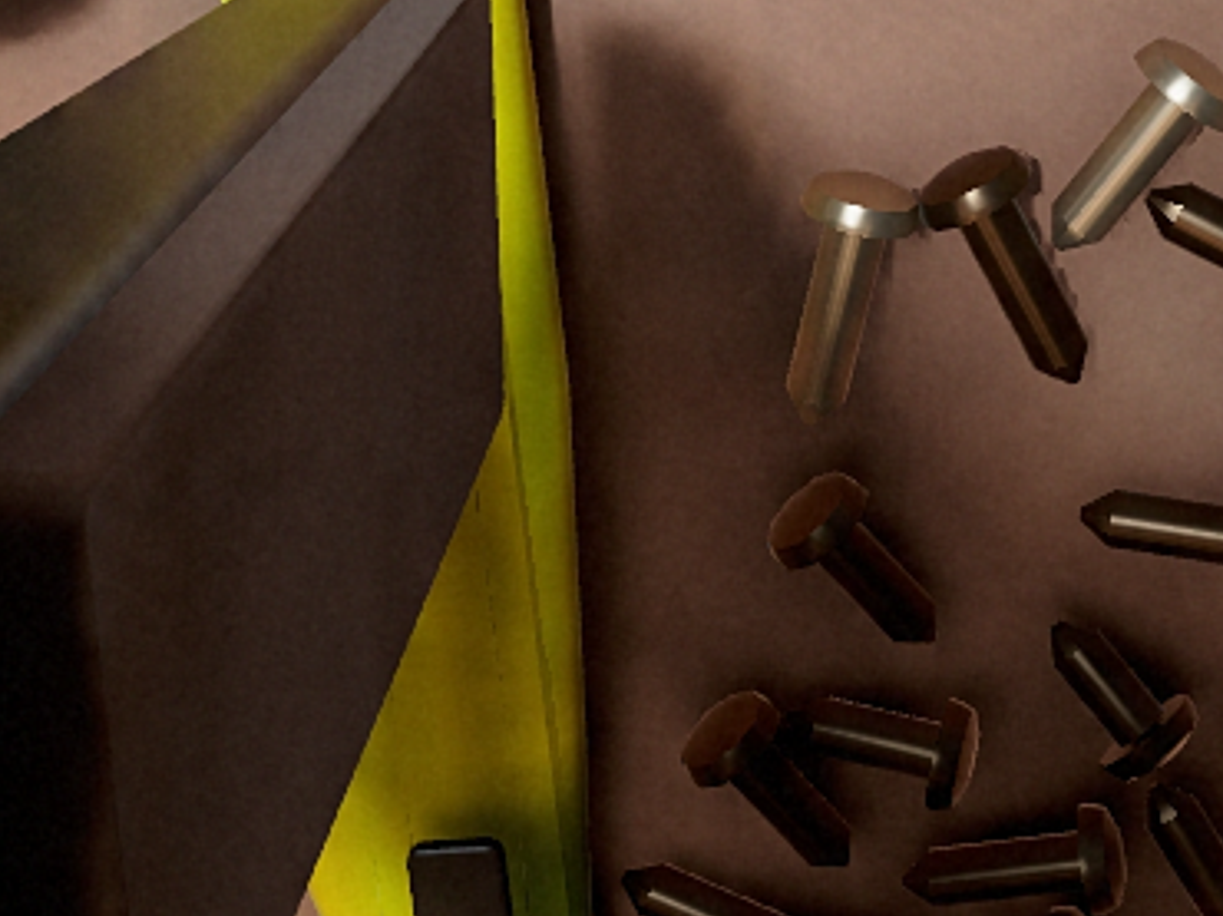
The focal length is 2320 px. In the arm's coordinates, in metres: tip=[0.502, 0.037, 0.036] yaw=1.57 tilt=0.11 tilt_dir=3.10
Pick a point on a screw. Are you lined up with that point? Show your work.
Screw: at (864, 725)
Going straight down, the gripper lands at: (897, 103)
Gap right in the picture ~ 0.000 m
Gap up in the picture ~ -0.037 m
Picture right, in the arm's axes = (cos(yaw), sin(yaw)) = (cos(1.57), sin(1.57)) = (0.001, 1.000)
Picture up, in the arm's axes = (-sin(yaw), cos(yaw)) = (-1.000, 0.001)
Move = gap right * picture right + gap up * picture up = 0.000 * (0.001, 1.000) + (-0.037) * (-1.000, 0.001) = (0.037, 0.000) m
Goal = tip + move = (0.502, 0.037) + (0.037, 0.000) = (0.539, 0.037) m
Distance to move = sqrt(0.037**2 + 0.000**2) = 0.037 m
Lined up (within 0.02 m)? 0.037 >= 0.02, so no
